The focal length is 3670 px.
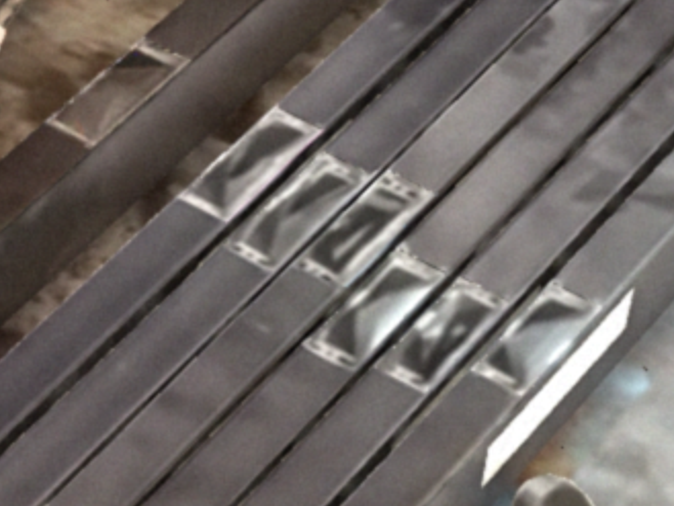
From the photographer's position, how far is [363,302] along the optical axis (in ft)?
3.378

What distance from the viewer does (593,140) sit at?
1089 mm

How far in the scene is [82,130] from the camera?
41.96 inches

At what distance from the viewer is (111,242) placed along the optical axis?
3.580 feet

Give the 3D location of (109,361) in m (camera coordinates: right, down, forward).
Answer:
(-0.062, 0.030, 1.002)

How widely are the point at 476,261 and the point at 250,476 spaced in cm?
11.0

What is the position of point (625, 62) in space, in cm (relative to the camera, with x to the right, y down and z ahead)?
(8.8, -5.8, 111.7)

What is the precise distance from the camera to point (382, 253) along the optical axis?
1.045 m

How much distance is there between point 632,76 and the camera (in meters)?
1.113

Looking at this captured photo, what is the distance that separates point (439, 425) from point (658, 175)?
0.128 meters

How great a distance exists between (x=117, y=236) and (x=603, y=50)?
0.524 feet

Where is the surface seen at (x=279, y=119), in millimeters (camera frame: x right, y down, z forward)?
(-17, -39, 1082)

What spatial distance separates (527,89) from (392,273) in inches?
3.72

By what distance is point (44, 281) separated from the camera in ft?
3.514

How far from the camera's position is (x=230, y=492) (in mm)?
971

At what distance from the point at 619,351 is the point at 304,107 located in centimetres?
11.8

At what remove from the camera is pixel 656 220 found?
3.499ft

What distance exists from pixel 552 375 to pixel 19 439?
0.497 feet
